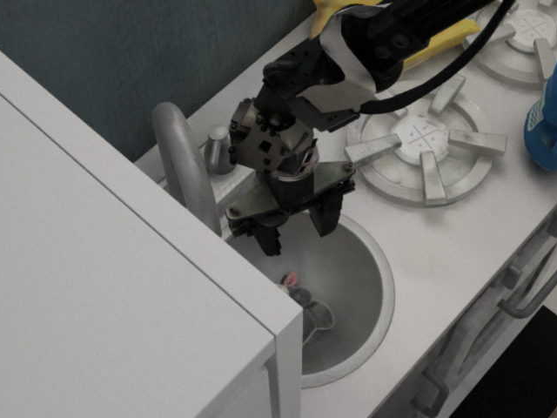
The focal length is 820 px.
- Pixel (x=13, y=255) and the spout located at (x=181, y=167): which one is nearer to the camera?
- Pixel (x=13, y=255).
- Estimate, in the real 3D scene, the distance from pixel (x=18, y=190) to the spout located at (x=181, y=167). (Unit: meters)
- 0.263 m.
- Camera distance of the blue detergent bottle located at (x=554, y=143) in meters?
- 0.669 m.
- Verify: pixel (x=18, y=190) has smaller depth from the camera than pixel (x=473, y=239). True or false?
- True.
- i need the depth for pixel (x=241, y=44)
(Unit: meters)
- 0.736 m.
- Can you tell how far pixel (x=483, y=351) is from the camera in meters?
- 1.023 m.
